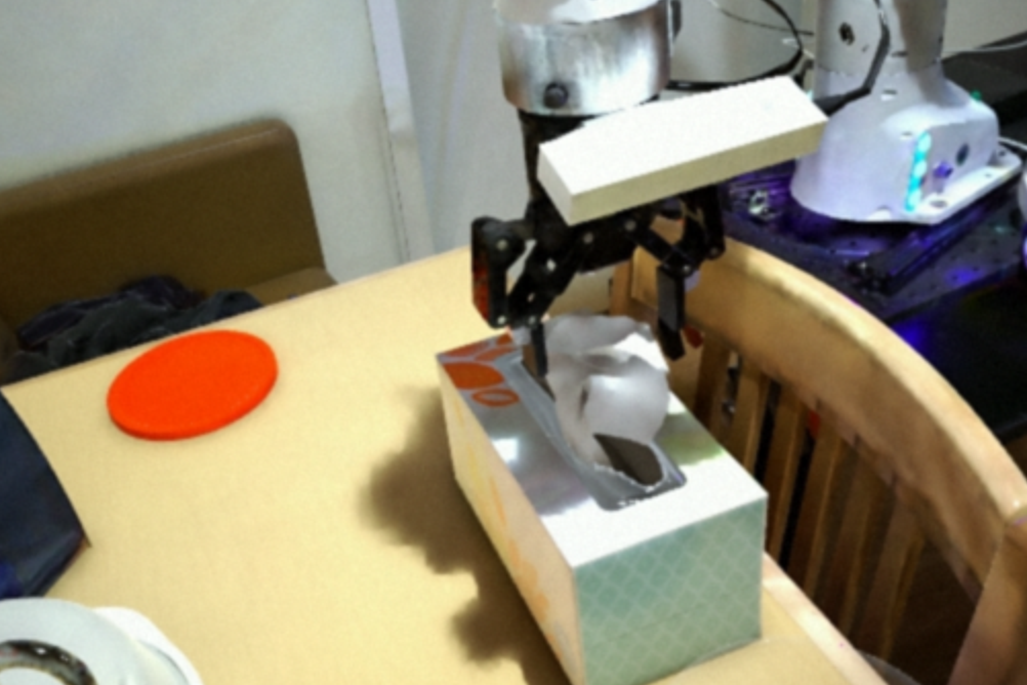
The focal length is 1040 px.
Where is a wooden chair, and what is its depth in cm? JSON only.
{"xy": [964, 493], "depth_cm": 60.8}
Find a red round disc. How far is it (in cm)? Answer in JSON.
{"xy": [165, 386], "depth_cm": 95.5}
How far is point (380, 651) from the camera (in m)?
0.672
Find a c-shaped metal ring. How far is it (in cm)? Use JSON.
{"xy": [83, 683], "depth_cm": 30.3}
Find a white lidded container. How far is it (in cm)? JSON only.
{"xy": [124, 616], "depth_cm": 61.4}
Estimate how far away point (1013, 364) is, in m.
0.872
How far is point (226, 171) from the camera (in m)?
1.720
